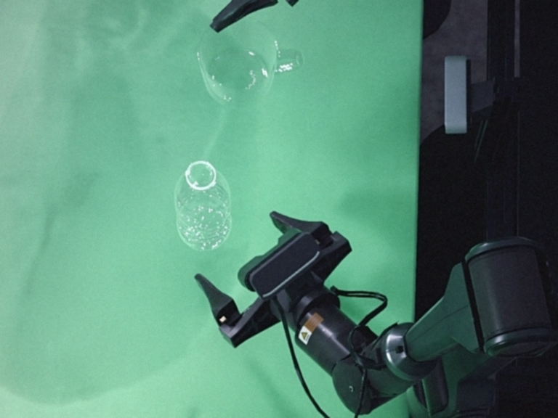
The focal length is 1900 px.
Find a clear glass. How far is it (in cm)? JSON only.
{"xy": [251, 44], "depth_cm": 216.3}
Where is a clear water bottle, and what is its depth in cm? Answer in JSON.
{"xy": [212, 191], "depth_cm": 196.7}
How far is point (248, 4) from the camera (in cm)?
195.2
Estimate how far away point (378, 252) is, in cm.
210.3
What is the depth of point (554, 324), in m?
1.697
